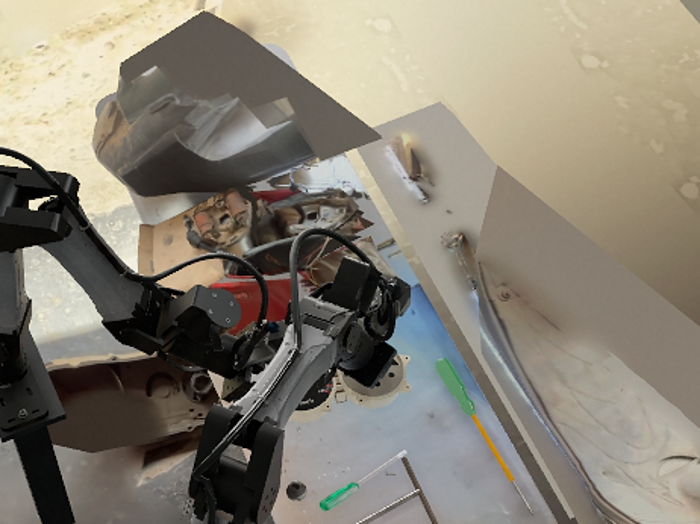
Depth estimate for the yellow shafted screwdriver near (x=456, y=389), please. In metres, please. 2.34 m.
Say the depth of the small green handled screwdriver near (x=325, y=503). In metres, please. The small green handled screwdriver near (x=325, y=503) sits about 2.24 m away.
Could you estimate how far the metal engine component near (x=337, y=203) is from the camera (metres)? 2.46 m from the camera.
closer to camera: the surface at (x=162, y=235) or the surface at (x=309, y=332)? Closer: the surface at (x=309, y=332)
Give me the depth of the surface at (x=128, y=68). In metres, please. About 2.54 m from the camera.
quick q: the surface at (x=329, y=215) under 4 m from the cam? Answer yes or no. Yes.
